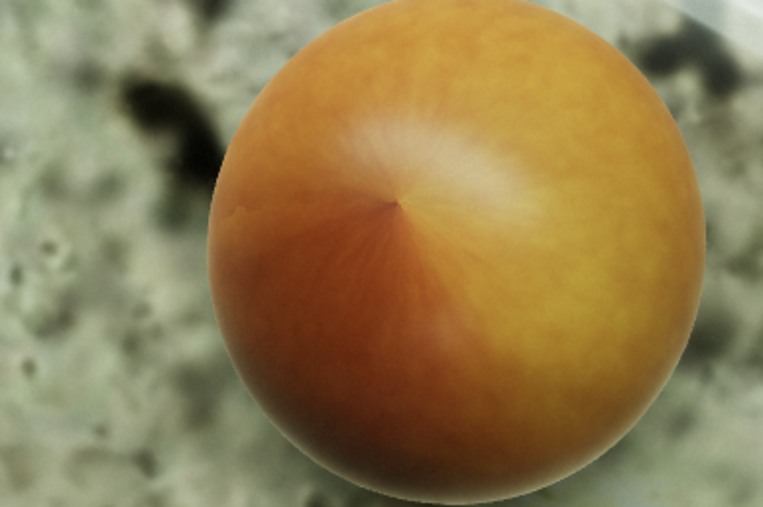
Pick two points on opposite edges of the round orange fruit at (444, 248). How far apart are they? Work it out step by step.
Physical span ≈ 5.7 cm
Opposite edges: (206, 248), (705, 248)
Span in pixels = 705 - 206 = 499 px
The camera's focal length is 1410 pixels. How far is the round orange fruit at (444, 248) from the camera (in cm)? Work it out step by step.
Depth = focal length × physical span / span in pixels = 1410 × 5.7 / 499 = 16.1 cm
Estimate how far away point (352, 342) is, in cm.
15.1
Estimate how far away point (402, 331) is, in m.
0.149
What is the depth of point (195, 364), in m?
0.201
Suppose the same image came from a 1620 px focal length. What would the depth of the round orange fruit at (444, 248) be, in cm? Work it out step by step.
Depth = focal length × physical span / span in pixels = 1620 × 5.7 / 499 = 18.5 cm
